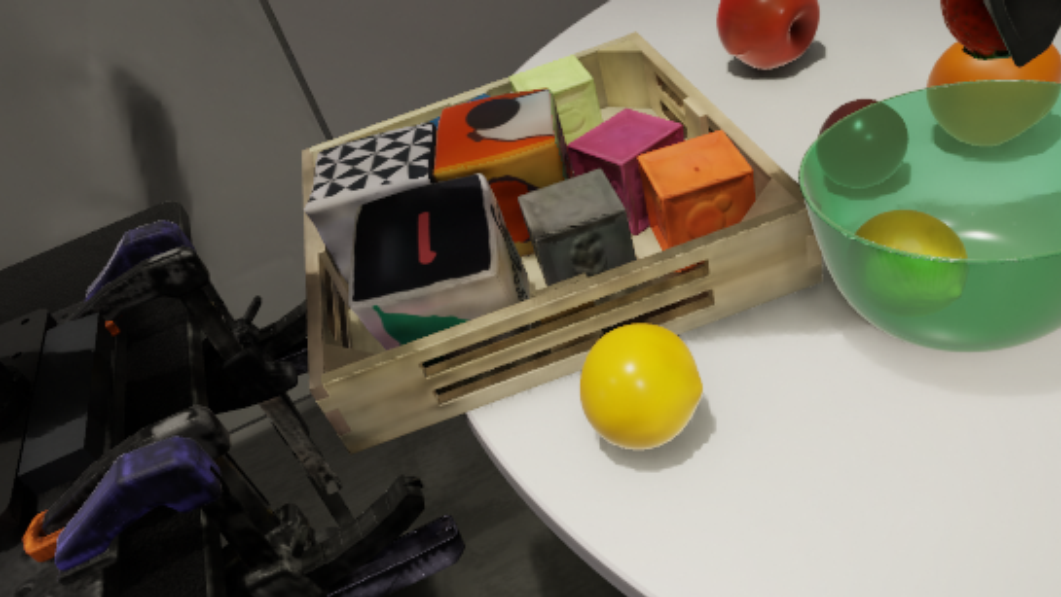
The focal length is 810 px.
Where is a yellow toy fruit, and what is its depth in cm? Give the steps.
Pixel: (623, 405)
Edge pixels: (595, 429), (683, 342)
Span in pixels = sqrt((683 - 595)**2 + (429 - 342)**2) = 124 px
Actual span ~ 5.8 cm
Distance = focal length * actual span / span in pixels = 810 * 5.8 / 124 = 37.9 cm
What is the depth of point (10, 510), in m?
0.392
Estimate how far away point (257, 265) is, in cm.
149.2
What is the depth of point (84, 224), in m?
1.337
